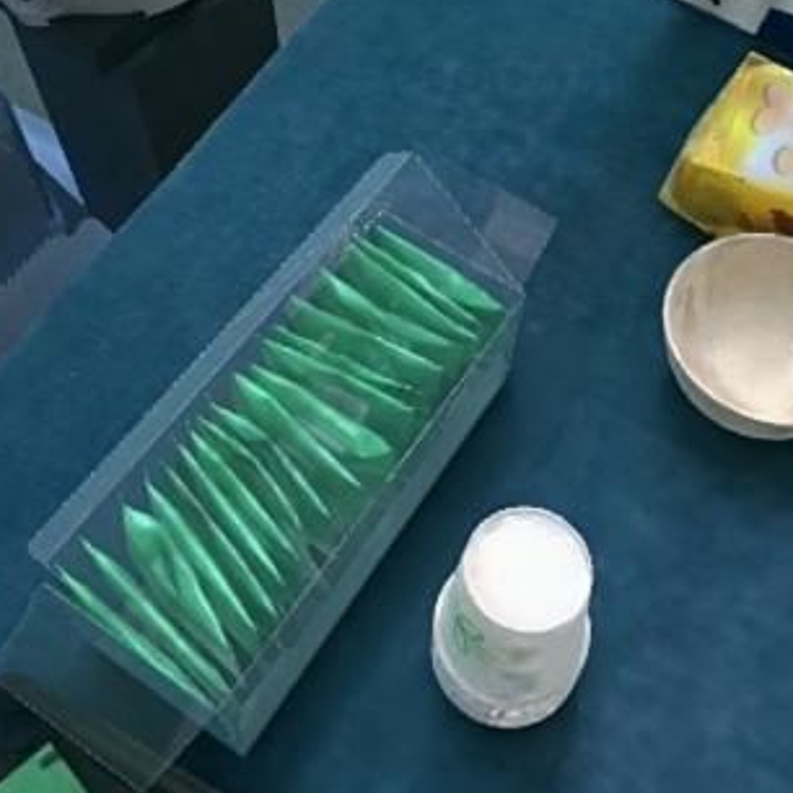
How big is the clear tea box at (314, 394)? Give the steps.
True span ≈ 31.9 cm
Edge pixels: (74, 740), (469, 171)
Apparent span = √((469 − 74)² + (740 − 171)²) = 693 px
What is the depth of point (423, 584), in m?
0.573
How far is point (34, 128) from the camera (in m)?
1.192
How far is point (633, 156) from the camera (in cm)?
72.8
